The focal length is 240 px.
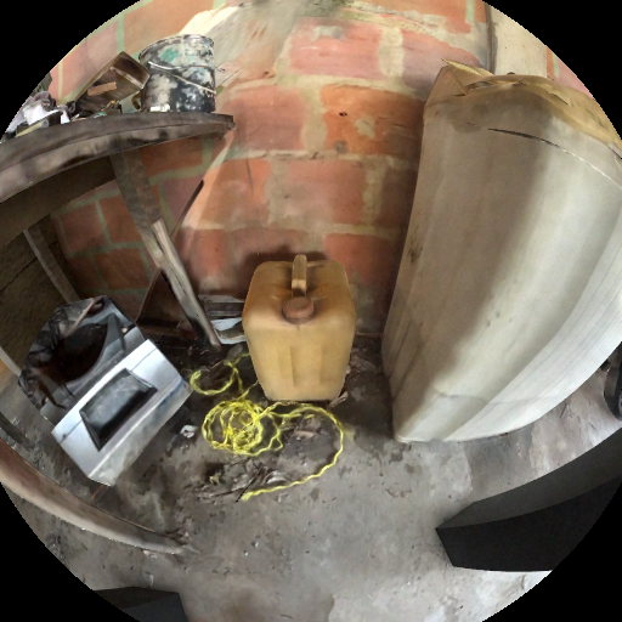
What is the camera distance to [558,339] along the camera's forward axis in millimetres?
224

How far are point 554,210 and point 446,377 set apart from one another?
309 millimetres

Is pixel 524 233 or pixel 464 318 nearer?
pixel 524 233

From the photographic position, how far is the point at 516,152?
6.30 inches

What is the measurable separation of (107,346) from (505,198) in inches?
24.72

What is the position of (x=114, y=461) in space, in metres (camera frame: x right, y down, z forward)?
(-0.329, 0.252, 0.260)

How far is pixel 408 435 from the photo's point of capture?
1.777 feet

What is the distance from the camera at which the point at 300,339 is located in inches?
19.19

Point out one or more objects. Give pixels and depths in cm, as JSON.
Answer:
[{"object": "silver boxy appliance", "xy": [101, 354], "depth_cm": 30.8}, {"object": "yellow jerrycan", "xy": [321, 357], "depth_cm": 54.1}, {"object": "large off-white slab", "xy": [469, 362], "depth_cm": 31.7}]

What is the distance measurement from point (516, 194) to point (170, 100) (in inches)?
20.90

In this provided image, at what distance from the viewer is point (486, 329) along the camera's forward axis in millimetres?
274

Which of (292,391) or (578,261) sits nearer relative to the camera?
(578,261)

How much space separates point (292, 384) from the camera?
23.88 inches

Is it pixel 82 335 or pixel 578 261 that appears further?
pixel 82 335

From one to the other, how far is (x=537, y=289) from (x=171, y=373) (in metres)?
0.563

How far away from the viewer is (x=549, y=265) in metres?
0.179

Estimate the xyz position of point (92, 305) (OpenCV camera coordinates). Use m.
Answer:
(-0.405, -0.010, 0.327)

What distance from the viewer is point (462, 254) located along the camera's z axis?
12.59 inches
